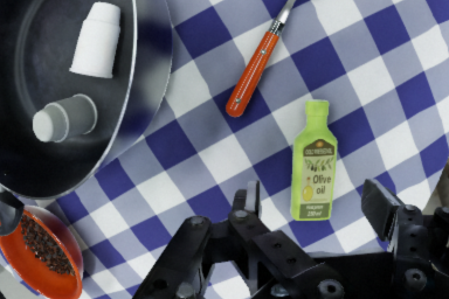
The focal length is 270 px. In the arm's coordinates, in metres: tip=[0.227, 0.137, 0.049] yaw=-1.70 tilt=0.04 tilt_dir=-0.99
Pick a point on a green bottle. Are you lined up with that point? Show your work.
Green bottle: pixel (310, 166)
Going straight down, the gripper lands at: (288, 141)
Offset right in the image: about 0.018 m
Offset up in the image: about -0.016 m
Image right, in the arm's axes = (cos(yaw), sin(yaw)) = (cos(-1.70), sin(-1.70)) = (-0.129, -0.992)
Image up, in the arm's axes = (-sin(yaw), cos(yaw)) = (0.992, -0.129)
Move = offset right * image right + offset up * image up = 0.018 * (-0.129, -0.992) + (-0.016) * (0.992, -0.129) = (-0.018, -0.016) m
Target = tip + move = (0.227, 0.137) + (-0.018, -0.016) = (0.209, 0.121) m
Length of the move = sqrt((-0.018)^2 + (-0.016)^2) = 0.024 m
Lined up (within 0.02 m)? 0.024 >= 0.02, so no
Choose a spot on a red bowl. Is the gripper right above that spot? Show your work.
Red bowl: pixel (54, 290)
Going straight down, the gripper lands at: (288, 141)
Offset right in the image: about -0.334 m
Offset up in the image: about -0.226 m
Image right, in the arm's axes = (cos(yaw), sin(yaw)) = (cos(-1.70), sin(-1.70)) = (-0.129, -0.992)
Image up, in the arm's axes = (-sin(yaw), cos(yaw)) = (0.992, -0.129)
Move = offset right * image right + offset up * image up = -0.334 * (-0.129, -0.992) + (-0.226) * (0.992, -0.129) = (-0.181, 0.360) m
Target = tip + move = (0.227, 0.137) + (-0.181, 0.360) = (0.046, 0.497) m
Length of the move = sqrt((-0.181)^2 + 0.360^2) = 0.403 m
Lined up (within 0.02 m)? 0.403 >= 0.02, so no
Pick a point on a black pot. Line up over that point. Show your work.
Black pot: pixel (5, 87)
Going straight down, the gripper lands at: (288, 141)
Offset right in the image: about -0.344 m
Offset up in the image: about 0.070 m
Image right, in the arm's axes = (cos(yaw), sin(yaw)) = (cos(-1.70), sin(-1.70)) = (-0.129, -0.992)
Image up, in the arm's axes = (-sin(yaw), cos(yaw)) = (0.992, -0.129)
Move = offset right * image right + offset up * image up = -0.344 * (-0.129, -0.992) + 0.070 * (0.992, -0.129) = (0.114, 0.332) m
Target = tip + move = (0.227, 0.137) + (0.114, 0.332) = (0.341, 0.469) m
Length of the move = sqrt(0.114^2 + 0.332^2) = 0.351 m
Already lined up (within 0.02 m)? 0.351 >= 0.02, so no
